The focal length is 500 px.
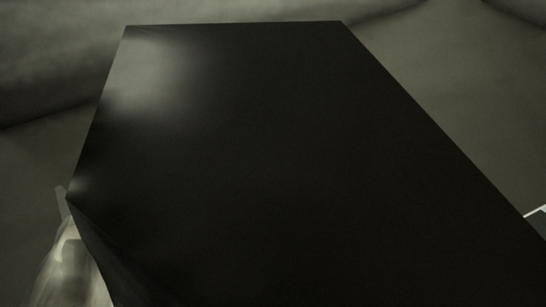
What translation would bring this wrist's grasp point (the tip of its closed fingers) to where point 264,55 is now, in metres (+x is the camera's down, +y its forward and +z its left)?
(-0.042, 0.011, -0.006)

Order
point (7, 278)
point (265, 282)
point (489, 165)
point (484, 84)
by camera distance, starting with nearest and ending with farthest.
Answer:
1. point (265, 282)
2. point (7, 278)
3. point (489, 165)
4. point (484, 84)

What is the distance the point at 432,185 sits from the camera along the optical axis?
0.094 meters

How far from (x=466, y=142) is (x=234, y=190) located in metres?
0.174

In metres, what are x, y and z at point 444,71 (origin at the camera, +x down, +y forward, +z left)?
(-0.047, 0.287, -0.099)

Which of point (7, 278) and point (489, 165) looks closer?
point (7, 278)

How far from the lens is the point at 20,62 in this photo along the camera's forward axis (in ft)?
0.839

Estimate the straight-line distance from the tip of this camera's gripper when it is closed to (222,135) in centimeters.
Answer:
2.4

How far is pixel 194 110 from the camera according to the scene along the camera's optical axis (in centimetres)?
11.2

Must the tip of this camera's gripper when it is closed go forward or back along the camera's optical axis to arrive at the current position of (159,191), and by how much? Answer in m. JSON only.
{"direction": "back", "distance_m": 0.025}

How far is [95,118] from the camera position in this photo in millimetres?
109

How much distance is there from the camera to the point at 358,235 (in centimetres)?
8.6

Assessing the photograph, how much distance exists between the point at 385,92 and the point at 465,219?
0.130 ft

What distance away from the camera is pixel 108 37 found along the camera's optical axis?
0.886 ft

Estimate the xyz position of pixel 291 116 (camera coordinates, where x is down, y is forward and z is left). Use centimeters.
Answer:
(-0.8, 11.0, -0.4)

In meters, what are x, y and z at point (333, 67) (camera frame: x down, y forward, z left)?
(-0.022, 0.125, -0.015)

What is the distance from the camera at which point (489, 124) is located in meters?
0.245

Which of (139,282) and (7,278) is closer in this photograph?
(139,282)

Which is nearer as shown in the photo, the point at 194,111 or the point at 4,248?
the point at 194,111

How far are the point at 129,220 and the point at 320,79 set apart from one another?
0.058 m

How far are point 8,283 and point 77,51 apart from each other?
13.0cm

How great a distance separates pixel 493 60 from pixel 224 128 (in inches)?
9.40

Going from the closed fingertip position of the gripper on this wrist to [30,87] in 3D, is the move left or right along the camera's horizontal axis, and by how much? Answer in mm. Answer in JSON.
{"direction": "left", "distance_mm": 120}

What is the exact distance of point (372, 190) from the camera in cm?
9.3

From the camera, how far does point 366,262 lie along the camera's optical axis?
0.267 feet

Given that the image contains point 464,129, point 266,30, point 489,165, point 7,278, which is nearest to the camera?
point 266,30

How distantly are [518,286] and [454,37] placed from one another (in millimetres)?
270
